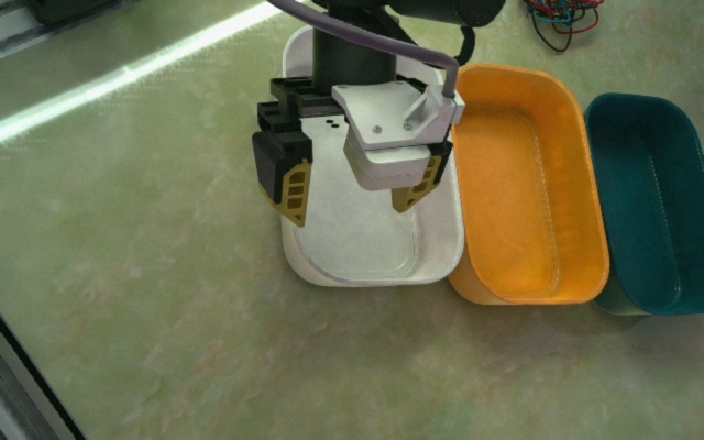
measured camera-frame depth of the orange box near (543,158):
31.9 in.
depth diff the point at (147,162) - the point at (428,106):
8.2 in.
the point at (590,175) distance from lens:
29.7 in.
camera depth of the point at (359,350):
26.3 in.
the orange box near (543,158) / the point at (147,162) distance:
16.7 in.
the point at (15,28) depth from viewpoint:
24.8 in.
